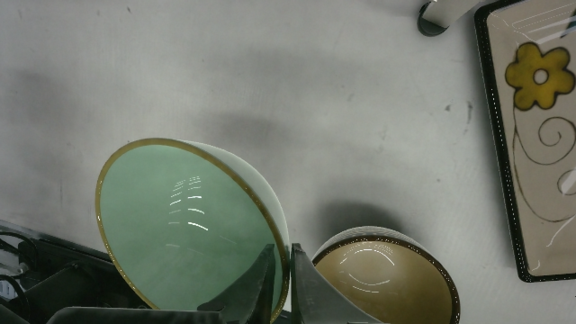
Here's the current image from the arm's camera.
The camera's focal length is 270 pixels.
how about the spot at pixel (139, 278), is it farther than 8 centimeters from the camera Yes
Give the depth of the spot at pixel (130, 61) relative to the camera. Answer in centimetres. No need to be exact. 27
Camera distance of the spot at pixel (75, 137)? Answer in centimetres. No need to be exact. 30
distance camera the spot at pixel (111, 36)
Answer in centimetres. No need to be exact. 27
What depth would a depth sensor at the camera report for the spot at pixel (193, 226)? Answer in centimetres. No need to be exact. 20
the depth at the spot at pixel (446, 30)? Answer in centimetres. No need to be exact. 21
